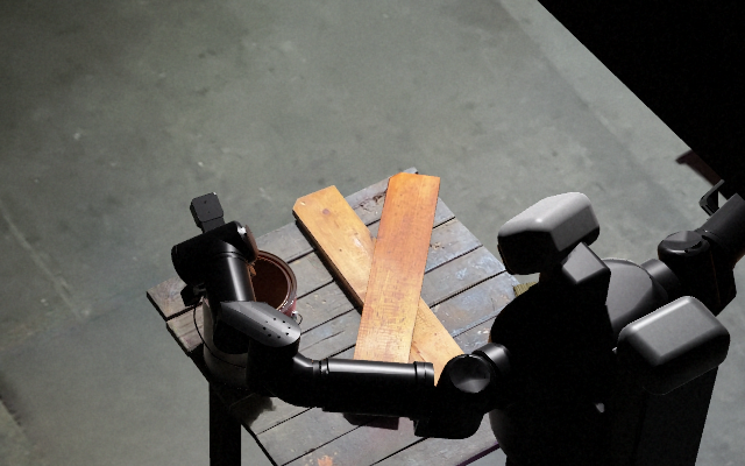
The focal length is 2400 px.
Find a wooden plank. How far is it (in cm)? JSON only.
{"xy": [402, 240], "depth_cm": 454.5}
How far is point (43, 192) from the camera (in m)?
5.742
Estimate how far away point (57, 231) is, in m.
5.662
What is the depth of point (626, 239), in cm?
572.5
